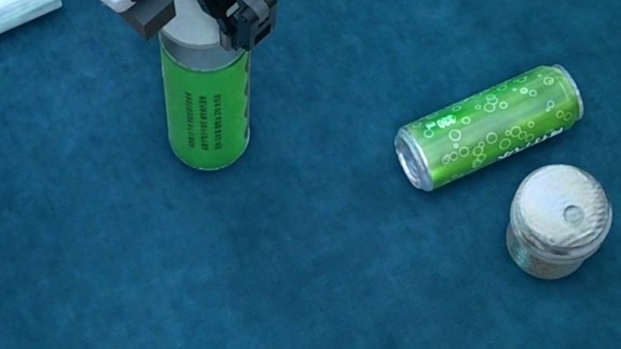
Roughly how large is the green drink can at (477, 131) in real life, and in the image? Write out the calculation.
Real span ~ 15.4 cm
Opposite edges: (401, 165), (577, 87)
Span in pixels = sqrt((577 - 401)**2 + (165 - 87)**2) = 193 px
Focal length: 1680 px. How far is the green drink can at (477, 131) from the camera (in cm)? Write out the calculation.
Depth = focal length * real span / span in pixels = 1680 * 15.4 / 193 = 134.1 cm
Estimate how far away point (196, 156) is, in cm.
135.4
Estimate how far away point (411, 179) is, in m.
1.36
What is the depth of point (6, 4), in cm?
140.2
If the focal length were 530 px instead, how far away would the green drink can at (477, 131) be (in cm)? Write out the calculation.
Depth = focal length * real span / span in pixels = 530 * 15.4 / 193 = 42.3 cm
